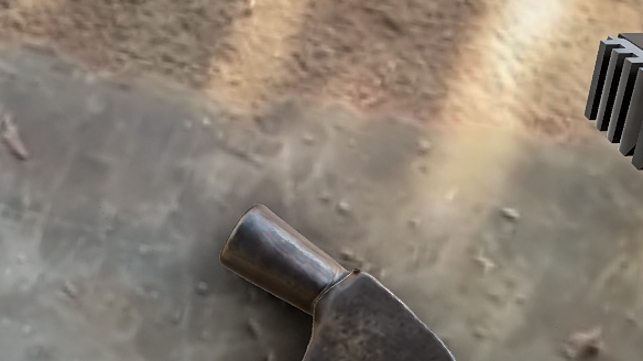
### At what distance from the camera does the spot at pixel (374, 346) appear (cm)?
21.0 centimetres, roughly.

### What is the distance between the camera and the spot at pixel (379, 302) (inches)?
I'd say 8.4 inches.

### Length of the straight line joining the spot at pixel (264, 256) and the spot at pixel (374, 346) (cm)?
I'd say 4.8 centimetres.

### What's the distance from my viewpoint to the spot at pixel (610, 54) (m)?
Its depth is about 0.092 metres.

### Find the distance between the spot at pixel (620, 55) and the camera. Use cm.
Roughly 8.8 centimetres from the viewpoint.

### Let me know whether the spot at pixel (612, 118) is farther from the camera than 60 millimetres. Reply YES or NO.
YES

